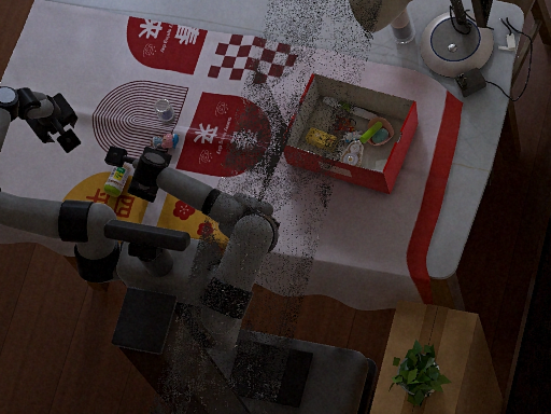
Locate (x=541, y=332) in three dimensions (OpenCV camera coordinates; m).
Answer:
(0.707, 0.333, 5.131)

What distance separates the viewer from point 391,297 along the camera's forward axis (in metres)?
4.533

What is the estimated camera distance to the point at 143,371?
13.577ft

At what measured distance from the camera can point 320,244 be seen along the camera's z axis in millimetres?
4478

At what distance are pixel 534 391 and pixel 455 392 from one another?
2.445ft

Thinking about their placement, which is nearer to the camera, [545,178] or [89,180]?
[89,180]

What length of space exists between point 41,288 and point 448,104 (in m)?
1.449

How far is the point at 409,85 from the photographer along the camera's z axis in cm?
458.0

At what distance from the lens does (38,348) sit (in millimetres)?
5348

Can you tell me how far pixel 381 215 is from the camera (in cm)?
447.2

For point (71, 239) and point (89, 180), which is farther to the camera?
point (89, 180)

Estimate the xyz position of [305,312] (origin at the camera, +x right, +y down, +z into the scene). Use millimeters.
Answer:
(80, 284, 5234)

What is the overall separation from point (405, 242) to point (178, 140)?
61.6 centimetres

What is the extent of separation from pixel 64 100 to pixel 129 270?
569 mm

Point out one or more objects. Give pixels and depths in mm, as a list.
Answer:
- black power adapter (474, 79): 4530 mm
- small plant (414, 373): 4266 mm
- toothpick jar (116, 175): 4606 mm
- pink dish (384, 121): 4542 mm
- clear jar (163, 110): 4627 mm

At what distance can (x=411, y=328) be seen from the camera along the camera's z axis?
4409mm

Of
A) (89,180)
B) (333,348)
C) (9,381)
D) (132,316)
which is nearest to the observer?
(132,316)

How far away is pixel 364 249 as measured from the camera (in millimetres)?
4451
